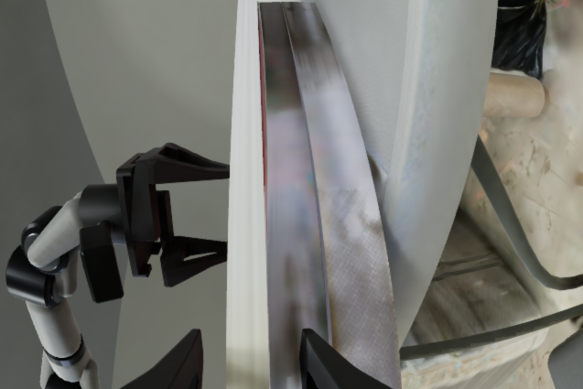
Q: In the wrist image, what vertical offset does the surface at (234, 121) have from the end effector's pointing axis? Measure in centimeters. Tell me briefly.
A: Go 6.8 cm up.
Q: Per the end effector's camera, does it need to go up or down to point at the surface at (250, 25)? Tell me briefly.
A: Up.
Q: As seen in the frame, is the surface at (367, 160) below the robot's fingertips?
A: No.
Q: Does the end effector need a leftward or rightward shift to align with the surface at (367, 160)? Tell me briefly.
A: Right for the surface at (367, 160).
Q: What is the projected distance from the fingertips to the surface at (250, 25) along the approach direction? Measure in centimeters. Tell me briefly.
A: About 10.7 cm along the axis.
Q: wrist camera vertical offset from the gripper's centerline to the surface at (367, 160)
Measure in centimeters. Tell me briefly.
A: The surface at (367, 160) is 4.3 cm up.
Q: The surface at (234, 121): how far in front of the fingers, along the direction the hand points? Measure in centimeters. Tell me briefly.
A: It's 5.0 cm.
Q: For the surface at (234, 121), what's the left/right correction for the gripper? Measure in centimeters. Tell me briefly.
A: About 0.6 cm to the left.
